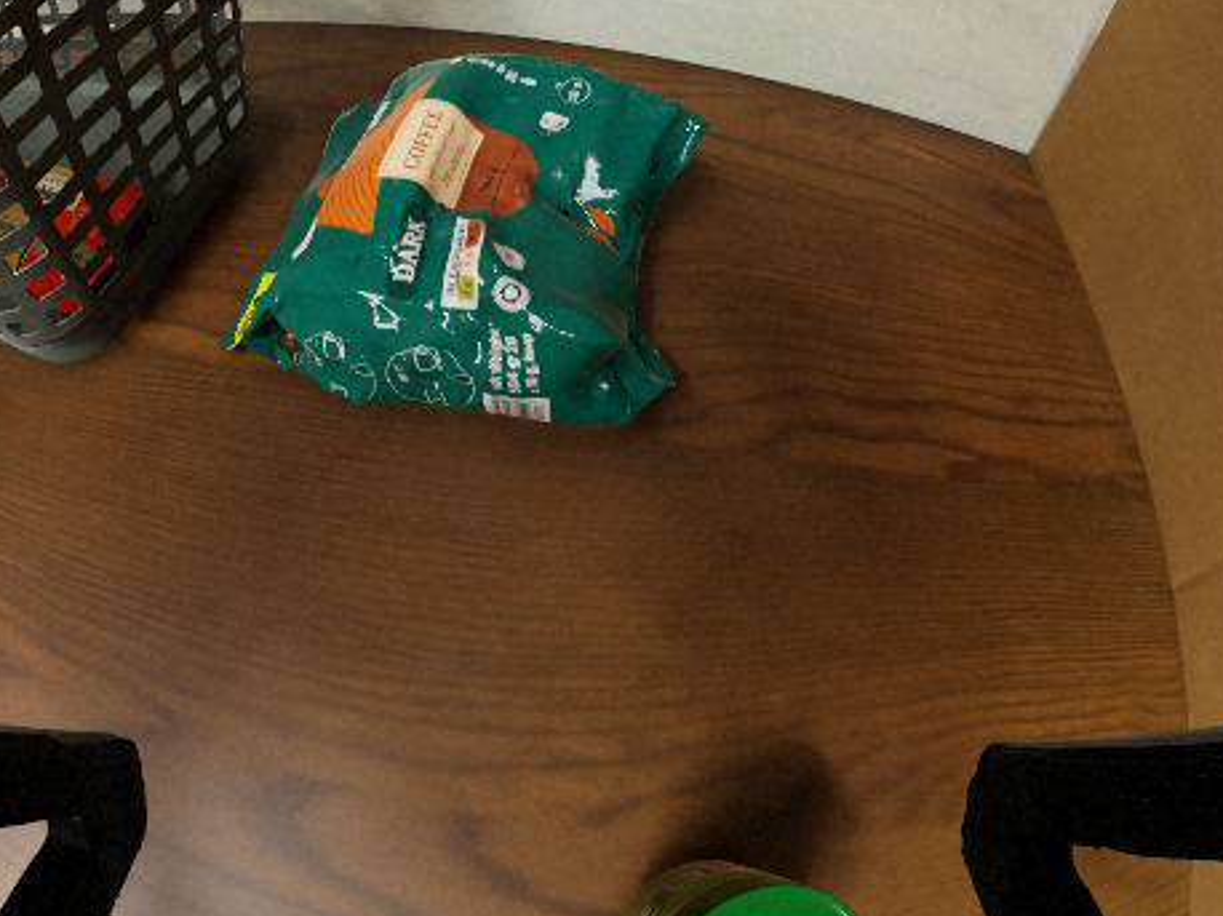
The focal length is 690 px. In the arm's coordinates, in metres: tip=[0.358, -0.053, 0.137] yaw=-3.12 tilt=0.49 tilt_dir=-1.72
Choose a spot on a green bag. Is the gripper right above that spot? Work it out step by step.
Green bag: pixel (476, 185)
Where the gripper would land: (516, 797)
Offset right in the picture: about -0.032 m
Offset up in the picture: about 0.266 m
Picture right, in the arm's axes = (cos(yaw), sin(yaw)) = (cos(-3.12), sin(-3.12)) = (-1.000, -0.022)
Picture up, in the arm's axes = (-sin(yaw), cos(yaw)) = (0.022, -1.000)
Move = offset right * picture right + offset up * picture up = -0.032 * (-1.000, -0.022) + 0.266 * (0.022, -1.000) = (0.038, -0.265) m
Goal = tip + move = (0.358, -0.053) + (0.038, -0.265) = (0.396, -0.318) m
Length of the move = sqrt(0.038^2 + (-0.265)^2) = 0.268 m
Lined up (within 0.02 m)? 0.268 >= 0.02, so no
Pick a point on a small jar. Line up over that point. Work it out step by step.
Small jar: pixel (666, 893)
Where the gripper would land: (516, 797)
Offset right in the picture: about 0.051 m
Offset up in the picture: about -0.035 m
Picture right, in the arm's axes = (cos(yaw), sin(yaw)) = (cos(-3.12), sin(-3.12)) = (-1.000, -0.022)
Picture up, in the arm's axes = (-sin(yaw), cos(yaw)) = (0.022, -1.000)
Move = offset right * picture right + offset up * picture up = 0.051 * (-1.000, -0.022) + (-0.035) * (0.022, -1.000) = (-0.052, 0.034) m
Goal = tip + move = (0.358, -0.053) + (-0.052, 0.034) = (0.306, -0.019) m
Length of the move = sqrt((-0.052)^2 + 0.034^2) = 0.062 m
Already lined up (within 0.02 m)? 0.062 >= 0.02, so no
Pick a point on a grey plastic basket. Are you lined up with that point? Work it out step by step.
Grey plastic basket: pixel (126, 118)
Where the gripper would land: (516, 797)
Offset right in the picture: about -0.201 m
Offset up in the picture: about 0.253 m
Picture right, in the arm's axes = (cos(yaw), sin(yaw)) = (cos(-3.12), sin(-3.12)) = (-1.000, -0.022)
Picture up, in the arm's axes = (-sin(yaw), cos(yaw)) = (0.022, -1.000)
Move = offset right * picture right + offset up * picture up = -0.201 * (-1.000, -0.022) + 0.253 * (0.022, -1.000) = (0.207, -0.249) m
Goal = tip + move = (0.358, -0.053) + (0.207, -0.249) = (0.565, -0.302) m
Length of the move = sqrt(0.207^2 + (-0.249)^2) = 0.324 m
Lined up (within 0.02 m)? 0.324 >= 0.02, so no
